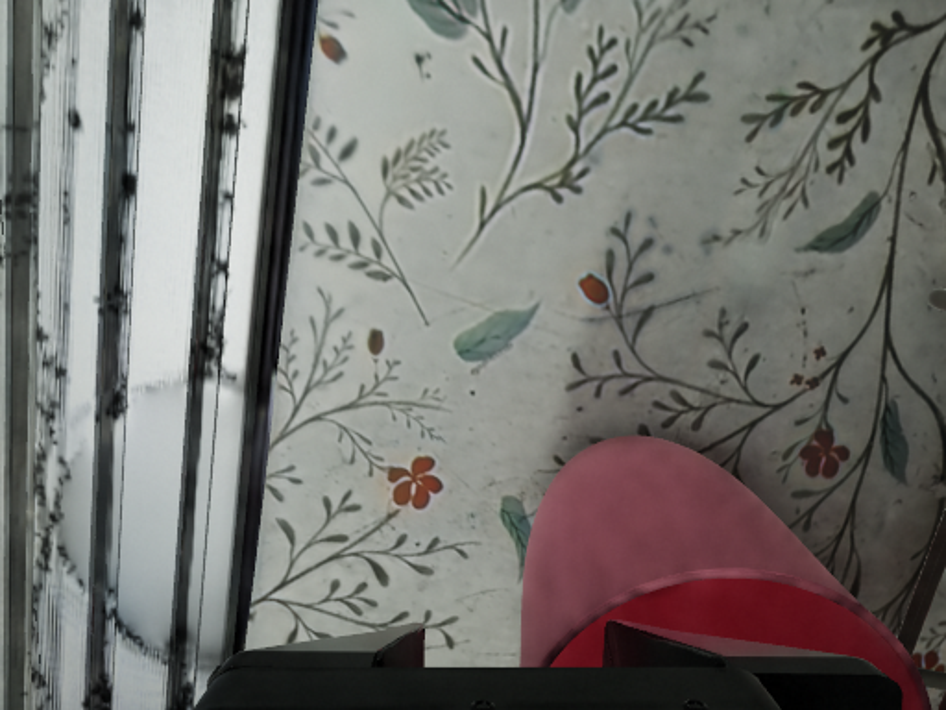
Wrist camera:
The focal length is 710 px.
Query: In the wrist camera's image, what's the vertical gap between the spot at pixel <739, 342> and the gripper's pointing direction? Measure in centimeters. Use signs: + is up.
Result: 6.9
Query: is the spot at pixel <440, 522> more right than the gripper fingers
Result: Nope
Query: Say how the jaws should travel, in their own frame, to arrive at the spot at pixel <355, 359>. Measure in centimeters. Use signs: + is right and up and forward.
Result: -4.7, 6.3, 7.0
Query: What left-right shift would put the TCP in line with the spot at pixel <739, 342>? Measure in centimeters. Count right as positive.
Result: 7.4
